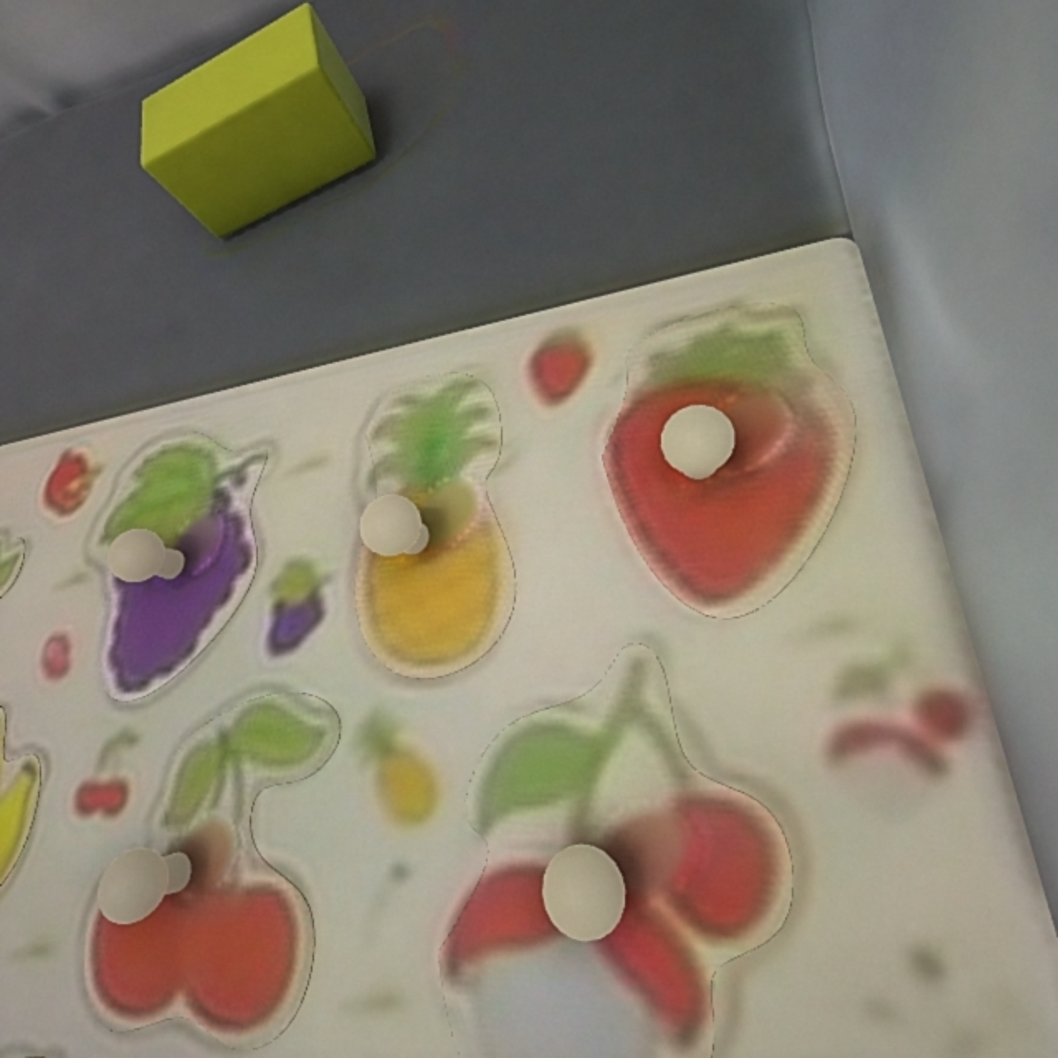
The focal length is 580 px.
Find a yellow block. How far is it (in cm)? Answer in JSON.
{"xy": [288, 134], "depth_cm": 15.9}
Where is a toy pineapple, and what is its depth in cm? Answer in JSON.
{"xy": [437, 610], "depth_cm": 11.7}
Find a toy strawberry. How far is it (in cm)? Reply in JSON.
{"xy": [741, 453], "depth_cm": 10.8}
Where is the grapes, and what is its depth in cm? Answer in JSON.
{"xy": [159, 557], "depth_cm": 13.2}
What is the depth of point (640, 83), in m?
0.150
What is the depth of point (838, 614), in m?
0.096
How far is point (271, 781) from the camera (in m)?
0.117
